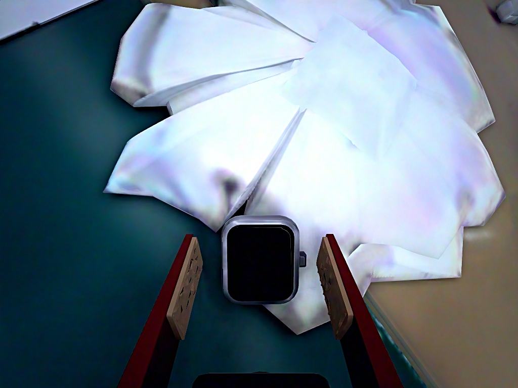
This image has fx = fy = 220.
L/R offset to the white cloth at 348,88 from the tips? 5.0 cm to the right
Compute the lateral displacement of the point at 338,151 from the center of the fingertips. 4.6 cm to the right
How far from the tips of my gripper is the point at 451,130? ~16.1 cm
